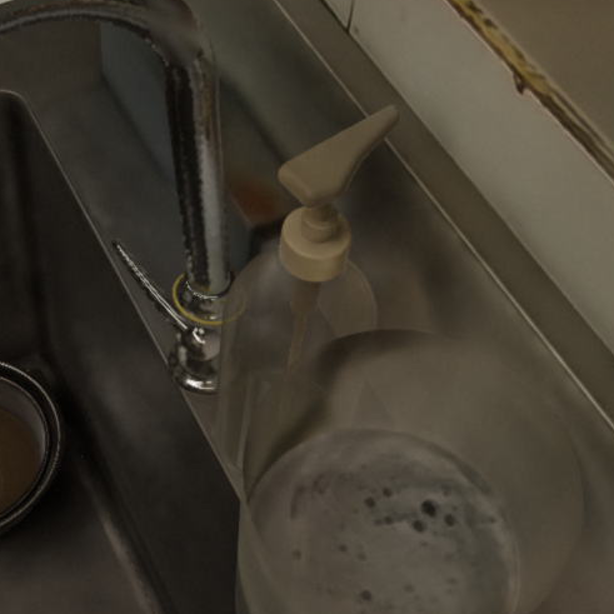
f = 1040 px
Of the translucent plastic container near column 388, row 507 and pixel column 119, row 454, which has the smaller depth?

the translucent plastic container near column 388, row 507

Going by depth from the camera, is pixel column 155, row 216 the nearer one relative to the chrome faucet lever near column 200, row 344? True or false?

false

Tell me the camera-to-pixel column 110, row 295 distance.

68.2 cm

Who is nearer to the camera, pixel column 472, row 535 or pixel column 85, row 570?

pixel column 472, row 535

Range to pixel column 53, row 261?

82.4 cm

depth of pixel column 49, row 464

87.2 cm

